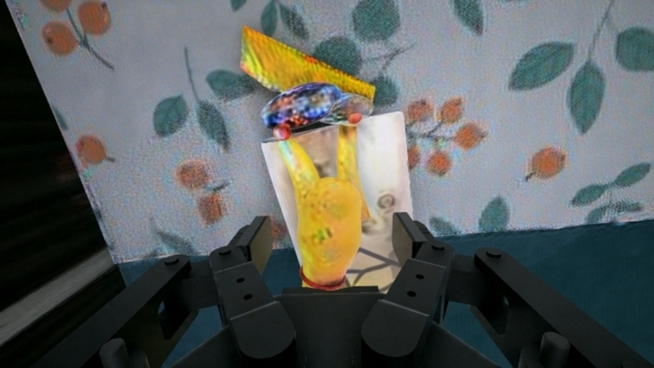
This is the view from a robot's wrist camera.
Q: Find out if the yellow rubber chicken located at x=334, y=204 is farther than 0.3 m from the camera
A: nope
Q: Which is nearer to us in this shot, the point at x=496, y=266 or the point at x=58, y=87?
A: the point at x=496, y=266
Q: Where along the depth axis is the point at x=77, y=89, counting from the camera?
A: 0.196 m
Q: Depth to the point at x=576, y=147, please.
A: 0.203 m
